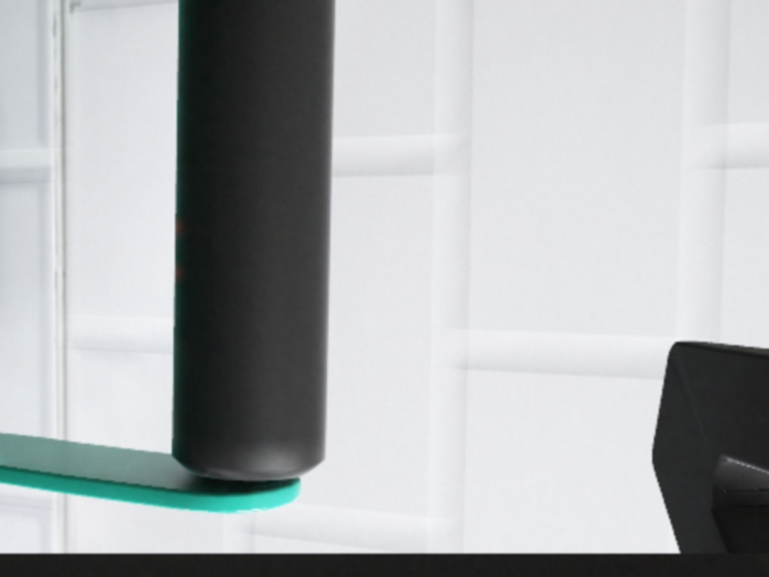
**How far forward of the tool tip is the teal heat press seen at (239, 307), along the tool axis?
(A) 3.9 cm
(B) 6.4 cm
(C) 2.4 cm
(D) 10.4 cm**
(B) 6.4 cm

**I want to point straight at pixel (603, 447). In my camera view, up or down?
(A) down
(B) up**
(A) down

**Would the tool's pointing direction hit within 0.86 cm of the teal heat press seen at (239, 307)?
(A) Yes
(B) No**
(B) No

